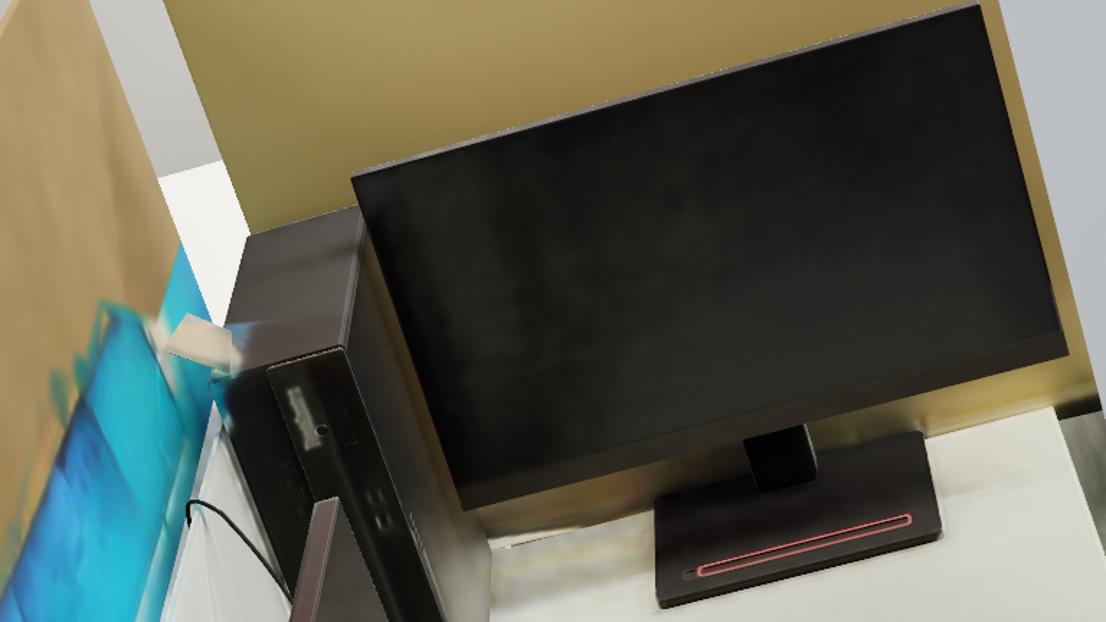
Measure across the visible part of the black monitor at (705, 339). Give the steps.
True size: about 48.6 cm
Edges: (430, 416), (1042, 246)
Size in pixels = sqrt((1042 - 430)^2 + (416 - 246)^2) = 635 px
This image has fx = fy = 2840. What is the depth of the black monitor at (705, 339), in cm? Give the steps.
Distance from the camera = focal length * true size / size in pixels = 2840 * 48.6 / 635 = 217.4 cm
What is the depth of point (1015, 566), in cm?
213.1
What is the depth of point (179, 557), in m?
2.009
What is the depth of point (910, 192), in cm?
212.9
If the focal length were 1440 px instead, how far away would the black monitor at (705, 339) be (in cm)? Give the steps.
Distance from the camera = focal length * true size / size in pixels = 1440 * 48.6 / 635 = 110.2 cm
